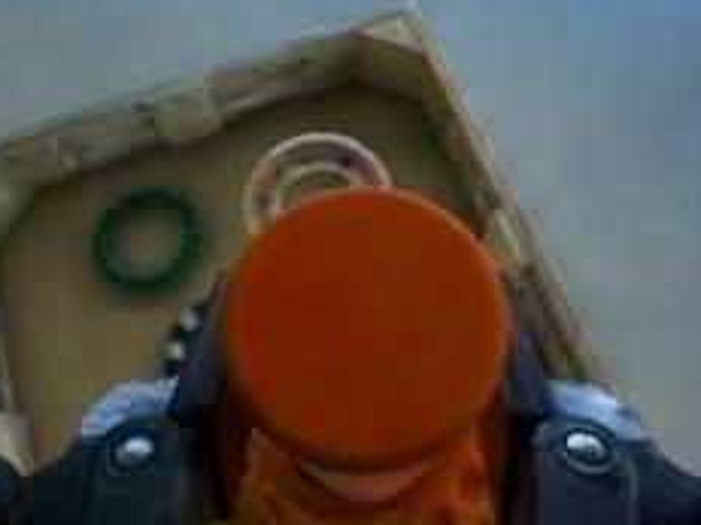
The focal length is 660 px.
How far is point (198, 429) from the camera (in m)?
0.087
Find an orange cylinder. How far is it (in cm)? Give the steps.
Position in the image: (402, 292)
Endpoints: (261, 228), (466, 433)
Size in the image = √((466 − 261)² + (433 − 228)²) = 290 px
Physical size ≈ 3.9 cm
Depth = focal length × physical size ÷ size in the image = 660 × 3.9 ÷ 290 = 8.9 cm
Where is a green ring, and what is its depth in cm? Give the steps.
Position in the image: (101, 256)
Endpoints: (139, 292), (156, 188)
Size in the image = √((156 − 139)² + (292 − 188)²) = 105 px
Physical size ≈ 6.0 cm
Depth = focal length × physical size ÷ size in the image = 660 × 6.0 ÷ 105 = 37.7 cm
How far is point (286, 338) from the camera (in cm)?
8.6
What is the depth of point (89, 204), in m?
0.384
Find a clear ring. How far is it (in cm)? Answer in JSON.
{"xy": [268, 201], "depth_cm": 35.9}
